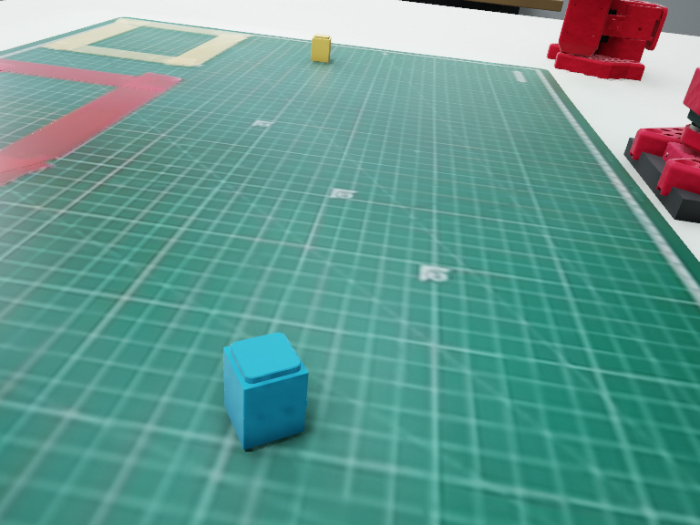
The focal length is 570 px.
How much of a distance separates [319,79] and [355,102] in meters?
0.064

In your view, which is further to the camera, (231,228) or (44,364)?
(231,228)

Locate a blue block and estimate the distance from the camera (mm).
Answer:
(277, 386), 131 mm

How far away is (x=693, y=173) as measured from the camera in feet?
0.953

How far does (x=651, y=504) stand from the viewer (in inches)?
5.31

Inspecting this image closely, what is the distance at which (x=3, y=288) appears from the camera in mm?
183

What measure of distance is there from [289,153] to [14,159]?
0.132m

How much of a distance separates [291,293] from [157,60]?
0.344 metres

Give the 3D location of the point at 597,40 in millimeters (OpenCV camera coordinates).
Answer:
(248, -223, 577)

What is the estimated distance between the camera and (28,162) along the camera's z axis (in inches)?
10.51

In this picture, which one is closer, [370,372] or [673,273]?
[370,372]

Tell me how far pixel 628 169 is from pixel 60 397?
33.0 centimetres

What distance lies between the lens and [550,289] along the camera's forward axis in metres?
0.215

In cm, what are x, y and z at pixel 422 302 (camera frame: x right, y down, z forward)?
(2.5, 1.4, 19.9)

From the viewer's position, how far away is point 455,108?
0.422 meters

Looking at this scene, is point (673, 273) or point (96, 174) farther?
point (96, 174)

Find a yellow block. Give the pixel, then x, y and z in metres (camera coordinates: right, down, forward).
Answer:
(324, 56), at (-0.023, -0.183, 0.510)

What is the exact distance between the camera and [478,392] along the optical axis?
16.3 centimetres

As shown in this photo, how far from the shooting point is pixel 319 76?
18.49 inches
